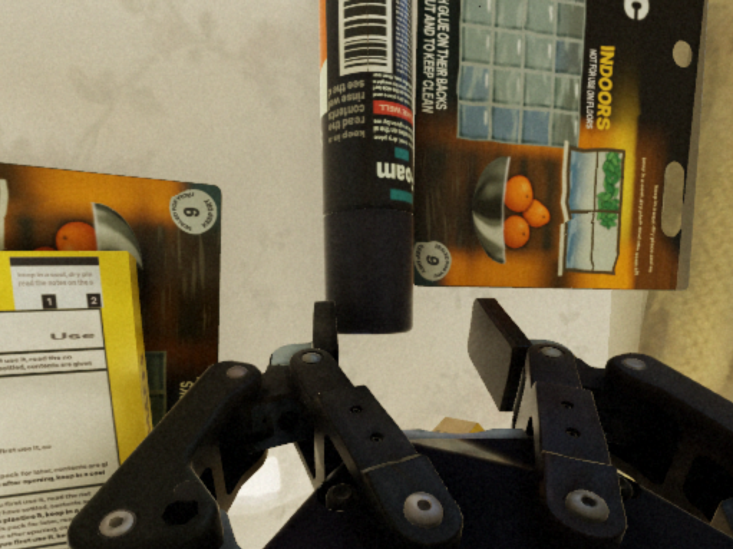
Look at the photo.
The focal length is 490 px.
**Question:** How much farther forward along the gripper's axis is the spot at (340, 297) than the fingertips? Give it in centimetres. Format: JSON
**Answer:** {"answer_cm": 0.9}

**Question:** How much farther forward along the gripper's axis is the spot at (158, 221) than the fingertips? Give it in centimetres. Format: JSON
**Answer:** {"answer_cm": 0.6}

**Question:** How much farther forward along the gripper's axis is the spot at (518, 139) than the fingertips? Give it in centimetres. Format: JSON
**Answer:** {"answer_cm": 5.1}

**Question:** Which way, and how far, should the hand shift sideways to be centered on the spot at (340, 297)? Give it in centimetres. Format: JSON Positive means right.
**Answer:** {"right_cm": -2.1}

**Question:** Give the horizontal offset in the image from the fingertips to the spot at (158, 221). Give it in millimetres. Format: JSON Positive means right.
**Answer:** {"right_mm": -81}

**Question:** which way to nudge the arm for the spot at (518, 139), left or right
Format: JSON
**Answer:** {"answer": "right"}

